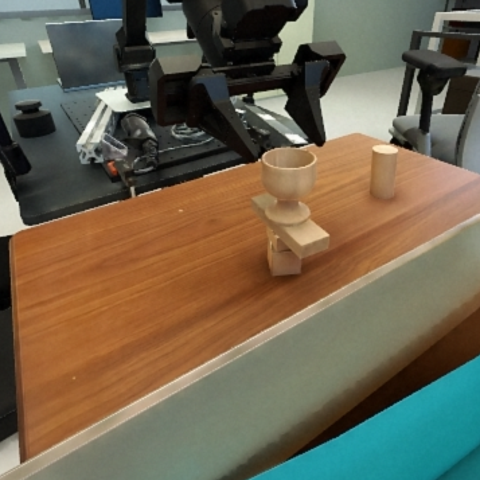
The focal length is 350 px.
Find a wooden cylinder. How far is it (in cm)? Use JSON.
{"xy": [385, 170], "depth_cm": 44.0}
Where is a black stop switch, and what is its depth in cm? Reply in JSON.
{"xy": [36, 120], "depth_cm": 79.0}
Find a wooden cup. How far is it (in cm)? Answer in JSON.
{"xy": [299, 174], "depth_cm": 27.4}
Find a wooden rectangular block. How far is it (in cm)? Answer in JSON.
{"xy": [299, 235], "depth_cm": 29.1}
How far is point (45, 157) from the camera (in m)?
0.698
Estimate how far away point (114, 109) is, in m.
0.785
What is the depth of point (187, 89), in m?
0.290
